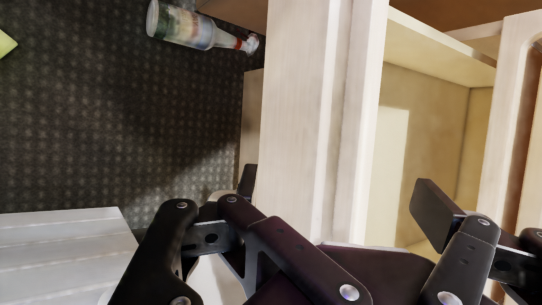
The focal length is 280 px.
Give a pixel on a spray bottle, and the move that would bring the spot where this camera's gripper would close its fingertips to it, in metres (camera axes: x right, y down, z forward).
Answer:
(190, 28), offset (-0.236, -0.319, 0.532)

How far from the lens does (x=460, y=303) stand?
0.227 feet

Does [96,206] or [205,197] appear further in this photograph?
[205,197]

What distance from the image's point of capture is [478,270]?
0.261ft

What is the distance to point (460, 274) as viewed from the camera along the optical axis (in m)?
0.08

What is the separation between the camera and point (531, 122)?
0.38m

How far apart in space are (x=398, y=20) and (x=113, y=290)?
344mm

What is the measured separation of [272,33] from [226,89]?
1.924 ft

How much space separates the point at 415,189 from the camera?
0.15 meters

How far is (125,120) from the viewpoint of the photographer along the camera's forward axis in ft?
2.36

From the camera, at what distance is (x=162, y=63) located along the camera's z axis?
75.4 centimetres

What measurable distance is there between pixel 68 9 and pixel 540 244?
0.83 m

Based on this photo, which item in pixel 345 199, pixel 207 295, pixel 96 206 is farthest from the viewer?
pixel 96 206

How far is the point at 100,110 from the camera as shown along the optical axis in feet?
2.25

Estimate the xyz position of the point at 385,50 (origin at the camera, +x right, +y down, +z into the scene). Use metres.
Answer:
(0.144, -0.129, 0.359)

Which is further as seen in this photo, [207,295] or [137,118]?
[137,118]

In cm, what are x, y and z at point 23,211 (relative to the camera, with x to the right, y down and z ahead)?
(-54.6, 12.9, 62.6)

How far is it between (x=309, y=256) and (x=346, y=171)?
152 mm
